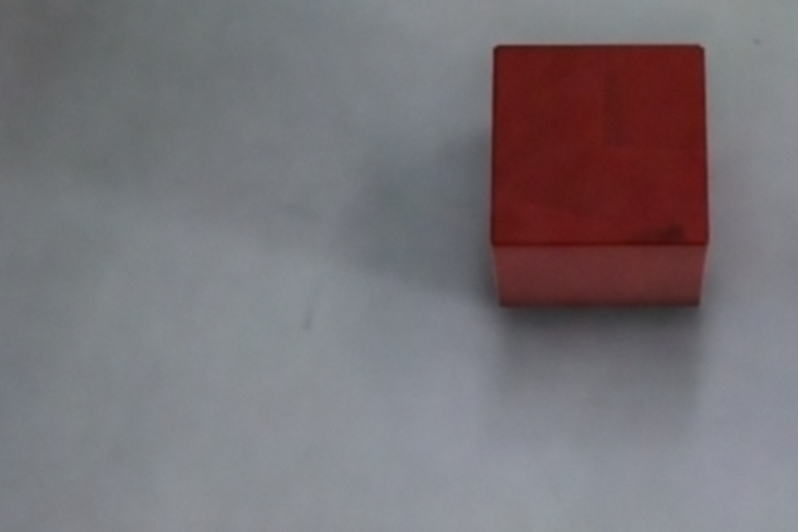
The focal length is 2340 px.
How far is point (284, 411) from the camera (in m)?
0.56
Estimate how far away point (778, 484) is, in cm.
55.5
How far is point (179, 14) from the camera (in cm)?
60.1
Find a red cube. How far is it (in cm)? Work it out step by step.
Position in the image: (629, 125)
Opposite edges: (491, 176), (707, 174)
Size in pixels = sqrt((707 - 491)**2 + (176 - 174)**2) = 216 px
True size ~ 4.9 cm
Depth = focal length * true size / size in pixels = 2340 * 4.9 / 216 = 53.1 cm
